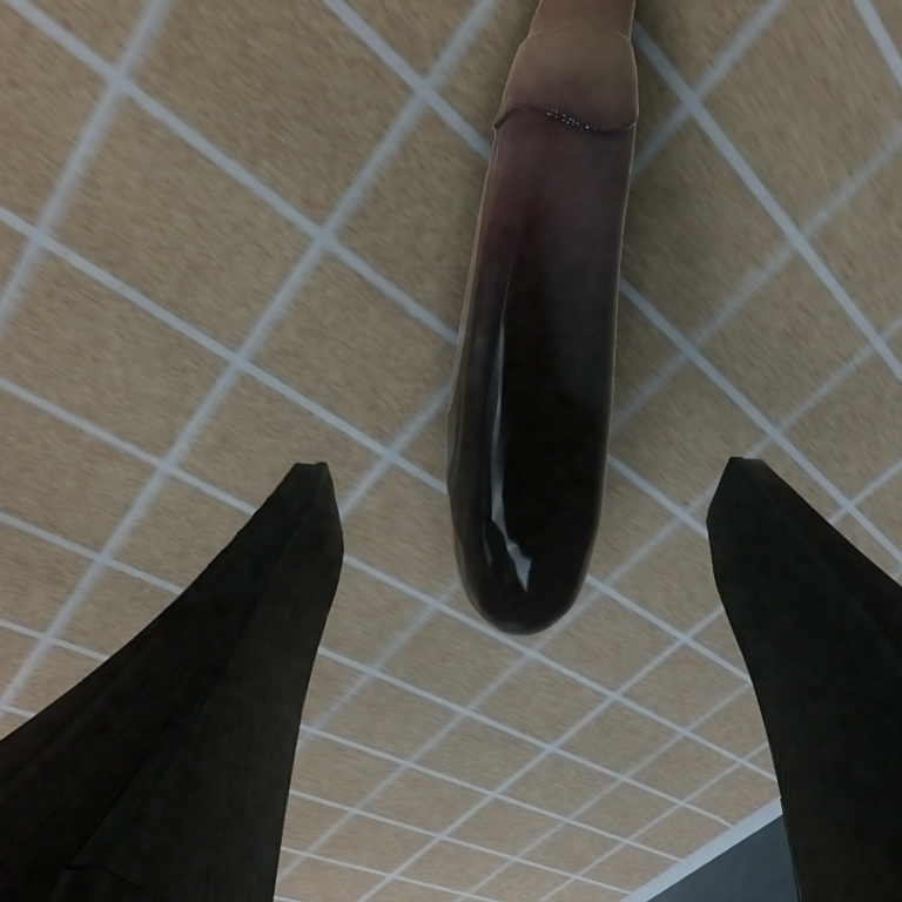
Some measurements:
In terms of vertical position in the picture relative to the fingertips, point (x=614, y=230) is further up.
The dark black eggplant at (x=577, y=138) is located 0.07 m from the end effector's fingertips.
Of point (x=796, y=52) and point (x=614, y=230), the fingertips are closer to point (x=614, y=230).
